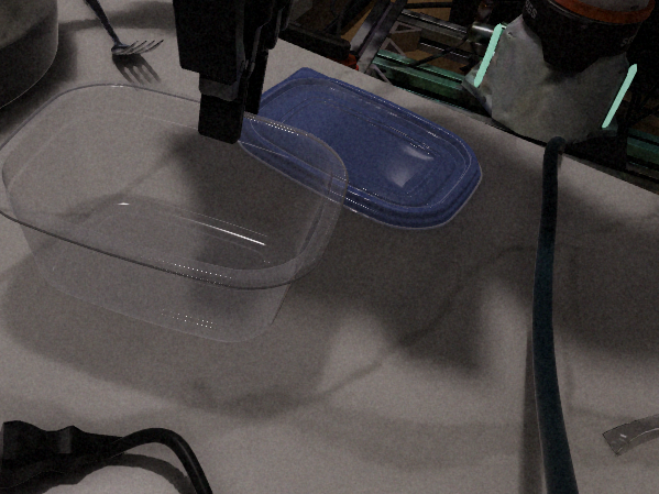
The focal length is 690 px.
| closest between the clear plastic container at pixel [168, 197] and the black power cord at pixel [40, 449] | the black power cord |
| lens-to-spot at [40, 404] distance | 29 centimeters |
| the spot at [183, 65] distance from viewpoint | 31 centimeters |
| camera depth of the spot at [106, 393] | 30 centimeters |
